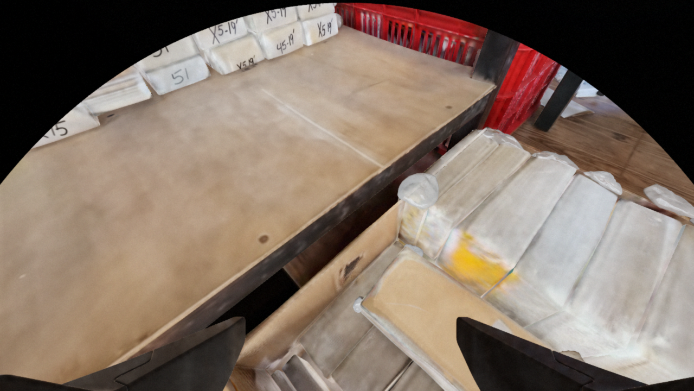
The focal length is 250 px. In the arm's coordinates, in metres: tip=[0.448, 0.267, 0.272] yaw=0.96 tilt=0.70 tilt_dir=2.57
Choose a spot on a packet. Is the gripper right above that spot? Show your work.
Packet: pixel (526, 193)
Going straight down, the gripper lands at: (355, 375)
Offset right in the picture ≈ 0.204 m
Offset up in the picture ≈ 0.166 m
Picture right, in the arm's axes = (cos(yaw), sin(yaw)) = (cos(0.96), sin(0.96)) = (0.574, 0.819)
Picture up, in the arm's axes = (-sin(yaw), cos(yaw)) = (-0.819, 0.574)
Move = offset right × picture right + offset up × picture up = 0.204 × (0.574, 0.819) + 0.166 × (-0.819, 0.574) = (-0.019, 0.262) m
New position = tip + move = (0.448, 0.267) + (-0.019, 0.262) = (0.429, 0.529) m
Length of the move = √((-0.019)² + 0.262²) = 0.263 m
Lined up (within 0.02 m)? 0.263 ≥ 0.02, so no
